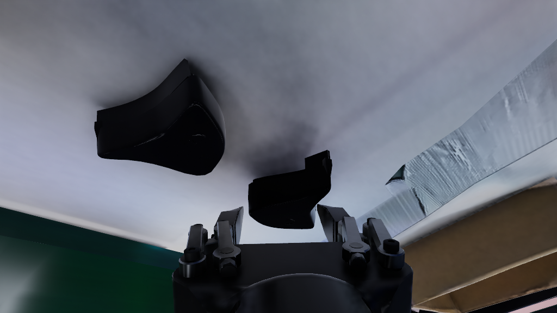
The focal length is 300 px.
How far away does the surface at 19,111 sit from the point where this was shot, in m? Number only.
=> 0.175
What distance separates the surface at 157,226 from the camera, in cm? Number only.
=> 28.7
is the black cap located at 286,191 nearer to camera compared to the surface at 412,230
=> yes
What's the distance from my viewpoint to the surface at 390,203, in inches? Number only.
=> 13.1
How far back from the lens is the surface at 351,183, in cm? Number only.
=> 28.8
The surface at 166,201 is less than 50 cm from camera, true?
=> yes
